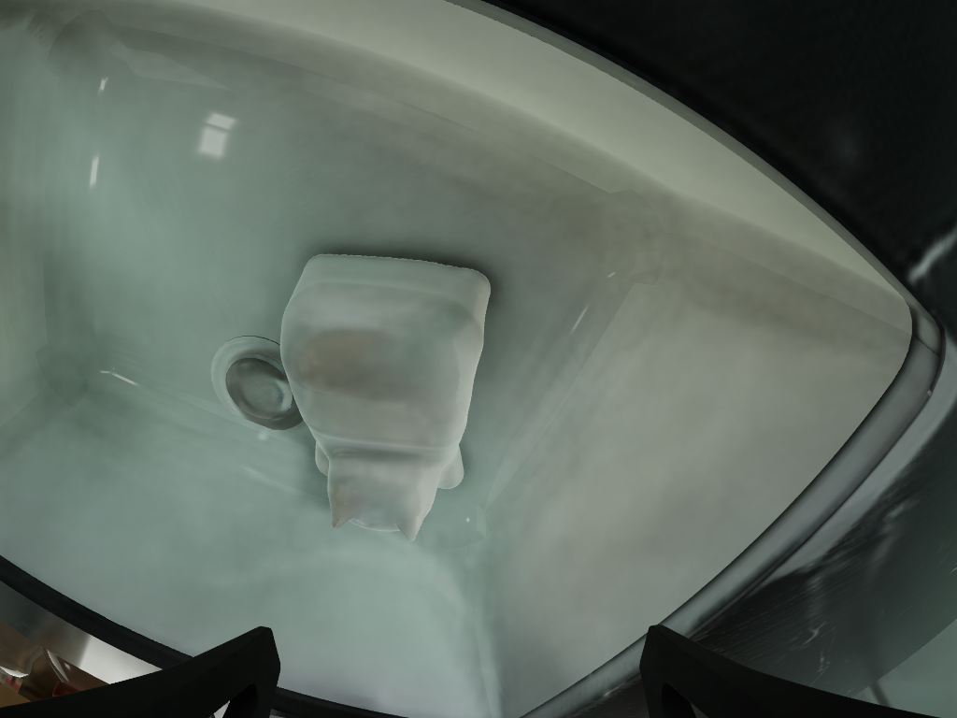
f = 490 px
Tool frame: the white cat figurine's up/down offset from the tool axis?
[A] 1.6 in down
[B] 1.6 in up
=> [B]
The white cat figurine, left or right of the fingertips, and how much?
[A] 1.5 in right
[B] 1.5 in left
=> [B]
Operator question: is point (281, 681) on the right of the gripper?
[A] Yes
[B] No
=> [B]
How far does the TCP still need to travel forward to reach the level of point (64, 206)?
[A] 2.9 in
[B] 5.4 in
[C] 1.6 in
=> [B]
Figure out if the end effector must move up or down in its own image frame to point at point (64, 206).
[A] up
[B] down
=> [A]
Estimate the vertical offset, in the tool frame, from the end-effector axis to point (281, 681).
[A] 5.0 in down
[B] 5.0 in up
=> [A]
